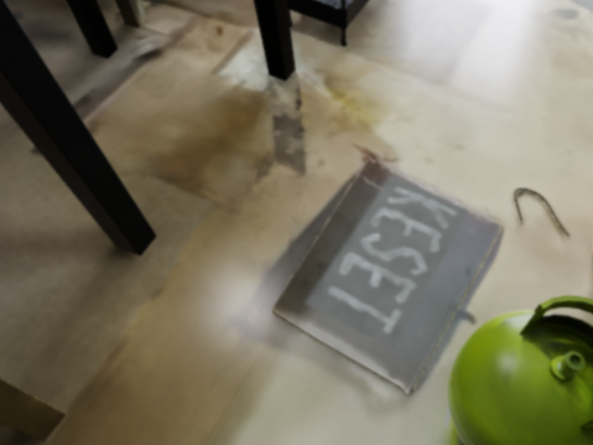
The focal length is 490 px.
Measured from the camera, the closer of point (x=513, y=186) and point (x=121, y=367) is point (x=121, y=367).
Looking at the grey doormat at (x=386, y=227) and the green gas cylinder at (x=556, y=417), the one further back is the grey doormat.
The distance between the lens and point (x=95, y=81) is one hundred forty centimetres.
The z-distance from the camera to point (x=45, y=389) is ninety-two centimetres.
Between the grey doormat at (x=386, y=227) and point (x=99, y=50), the distance is eighty-eight centimetres.
The Euclidean distance from the green gas cylinder at (x=556, y=417) to point (x=513, y=186) measures sixty-six centimetres.
Measured from the camera, point (x=463, y=158) sits behind point (x=342, y=350) by twenty-seven centimetres.
